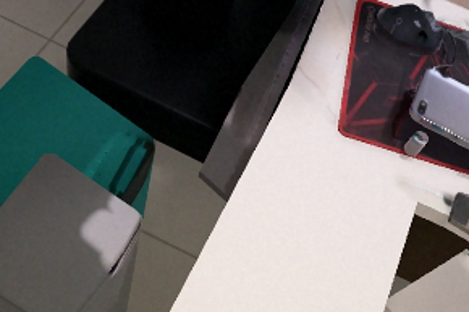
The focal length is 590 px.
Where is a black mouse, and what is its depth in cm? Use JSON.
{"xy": [421, 28], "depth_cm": 78.0}
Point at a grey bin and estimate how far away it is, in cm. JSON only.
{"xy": [49, 252], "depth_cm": 78.5}
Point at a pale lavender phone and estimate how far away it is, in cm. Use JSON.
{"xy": [443, 96], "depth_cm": 71.0}
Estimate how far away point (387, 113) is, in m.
0.735
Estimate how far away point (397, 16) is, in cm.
78.4
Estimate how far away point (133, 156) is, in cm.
114.8
